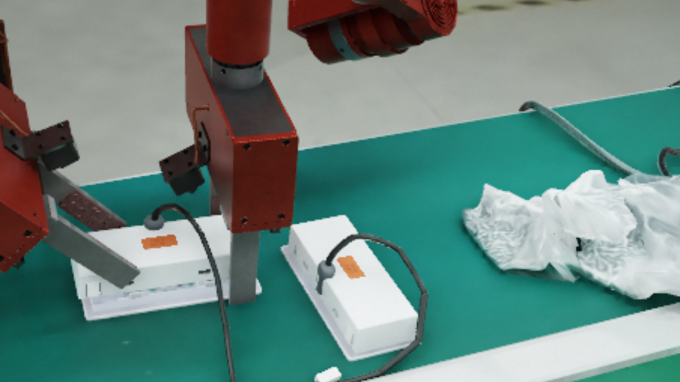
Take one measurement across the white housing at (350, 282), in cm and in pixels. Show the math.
Physical span ≈ 5.4 cm
Endpoints: (322, 301), (380, 264)
Apparent span = √((380 - 322)² + (301 - 264)²) = 69 px
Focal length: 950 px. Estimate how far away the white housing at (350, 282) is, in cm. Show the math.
Depth = focal length · physical span / apparent span = 950 · 5.4 / 69 = 74.3 cm
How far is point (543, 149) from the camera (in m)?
0.94
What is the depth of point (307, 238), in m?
0.77
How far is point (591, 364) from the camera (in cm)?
70.8
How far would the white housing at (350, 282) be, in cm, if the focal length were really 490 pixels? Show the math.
Depth = focal length · physical span / apparent span = 490 · 5.4 / 69 = 38.3 cm
